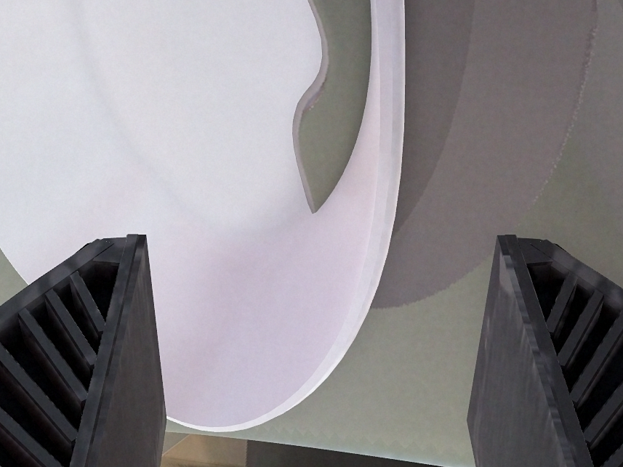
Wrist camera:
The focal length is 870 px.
Measured from the camera, the point at (x=163, y=234) is two hundred eighteen millimetres away.
The actual distance between the point at (x=304, y=11) and the point at (x=179, y=350) is close to ninety-three millimetres.
Of the two, the point at (x=19, y=362) and the point at (x=601, y=188), the one nearest the camera is the point at (x=19, y=362).
The camera is separated from the point at (x=304, y=11) by one hundred fifty-three millimetres.
The direct distance between the point at (x=102, y=59) and the point at (x=19, y=362) works out to one hundred fifty millimetres.
Taking depth into account, the point at (x=601, y=188) and the point at (x=163, y=234) are one hundred twenty-two millimetres apart.
Measured from the camera, the point at (x=179, y=350) is two hundred nine millimetres away.
